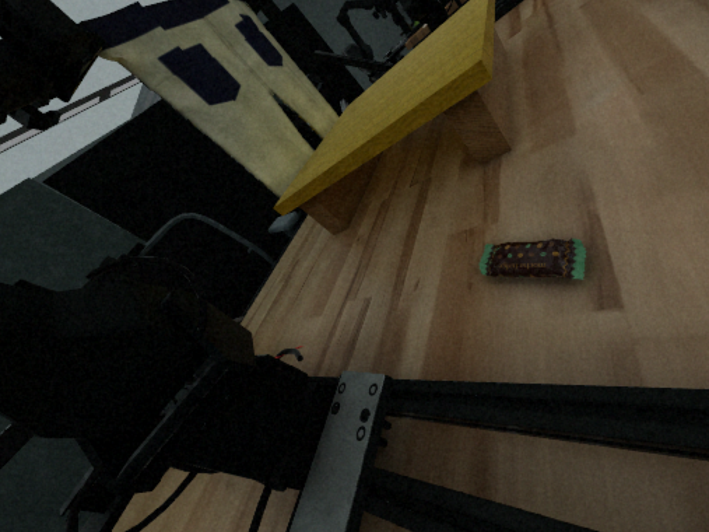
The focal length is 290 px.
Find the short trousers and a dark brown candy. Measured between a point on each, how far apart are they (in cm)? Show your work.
Short trousers: at (213, 63), depth ≈ 45.6 cm
Dark brown candy: at (506, 261), depth ≈ 21.7 cm
Offset across the image ≈ 46.8 cm
Depth offset = 45.6 − 21.7 = 23.9 cm
Straight-line distance = √(offset across the image² + depth offset²) = √(46.8² + 23.9²) = 52.5 cm
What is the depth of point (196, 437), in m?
0.173
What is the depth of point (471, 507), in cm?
13.2
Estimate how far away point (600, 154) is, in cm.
24.1
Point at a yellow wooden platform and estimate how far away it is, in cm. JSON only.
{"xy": [434, 77], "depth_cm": 31.8}
